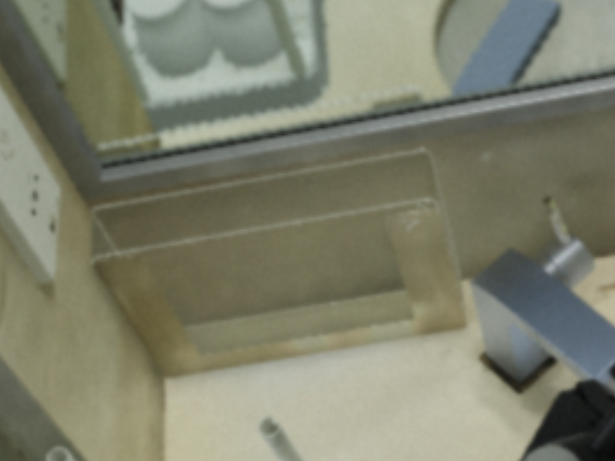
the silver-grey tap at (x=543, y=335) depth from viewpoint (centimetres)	102.8
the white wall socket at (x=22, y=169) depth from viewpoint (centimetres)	95.1
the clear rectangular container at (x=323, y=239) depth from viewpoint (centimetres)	108.2
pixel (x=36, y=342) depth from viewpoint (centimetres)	94.8
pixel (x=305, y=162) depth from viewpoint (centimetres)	108.4
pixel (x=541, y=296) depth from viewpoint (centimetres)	104.9
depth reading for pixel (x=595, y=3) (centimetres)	97.1
